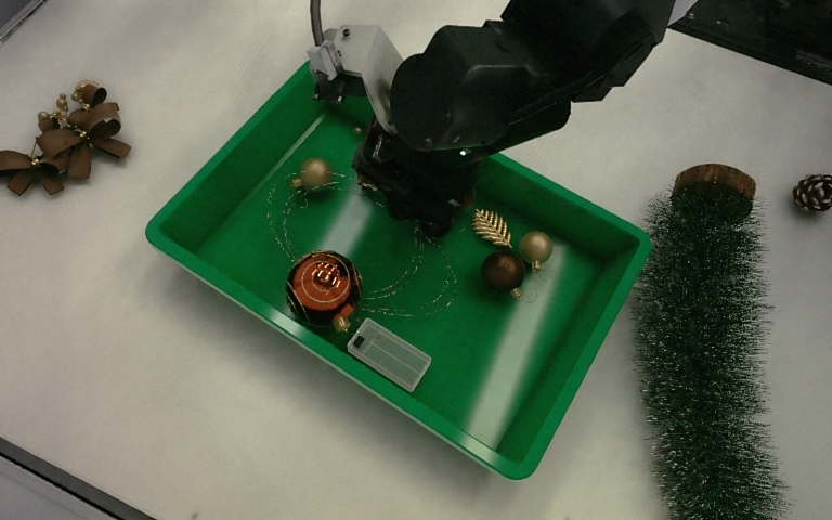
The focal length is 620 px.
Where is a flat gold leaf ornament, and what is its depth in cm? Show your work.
Location: (482, 218)
Edge pixels: (474, 222), (510, 231)
Apparent size = √((510 - 474)² + (231 - 222)²) = 37 px
Physical size ≈ 3.5 cm
Depth = focal length × physical size / apparent size = 620 × 3.5 / 37 = 58.6 cm
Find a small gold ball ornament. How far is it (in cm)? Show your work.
Location: (307, 179)
Edge pixels: (300, 168), (329, 187)
Apparent size = √((329 - 300)² + (187 - 168)²) = 35 px
Physical size ≈ 3.2 cm
Depth = focal length × physical size / apparent size = 620 × 3.2 / 35 = 56.7 cm
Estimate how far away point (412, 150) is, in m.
0.467
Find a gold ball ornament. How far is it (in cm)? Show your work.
Location: (530, 252)
Edge pixels: (524, 260), (548, 237)
Apparent size = √((548 - 524)² + (260 - 237)²) = 33 px
Physical size ≈ 3.0 cm
Depth = focal length × physical size / apparent size = 620 × 3.0 / 33 = 56.4 cm
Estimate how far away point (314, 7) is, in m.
0.421
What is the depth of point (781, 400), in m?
0.548
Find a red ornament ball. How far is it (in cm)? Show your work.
Location: (330, 296)
Edge pixels: (284, 279), (361, 296)
Apparent size = √((361 - 284)² + (296 - 279)²) = 79 px
Physical size ≈ 6.5 cm
Depth = focal length × physical size / apparent size = 620 × 6.5 / 79 = 51.0 cm
